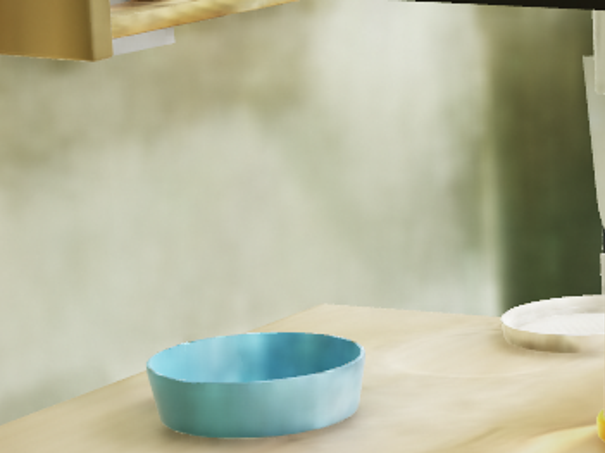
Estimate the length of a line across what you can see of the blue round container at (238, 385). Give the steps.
True size: about 10.1 cm
Edges: (149, 385), (361, 385)
Apparent size = 361 - 149 = 212 px
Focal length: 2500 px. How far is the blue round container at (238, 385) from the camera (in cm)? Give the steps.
Depth = focal length * true size / apparent size = 2500 * 10.1 / 212 = 119.1 cm
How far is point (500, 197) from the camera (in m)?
1.681
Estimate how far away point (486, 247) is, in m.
1.670
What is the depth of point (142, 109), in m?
1.323
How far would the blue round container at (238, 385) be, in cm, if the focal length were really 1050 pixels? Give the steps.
Depth = focal length * true size / apparent size = 1050 * 10.1 / 212 = 50.0 cm
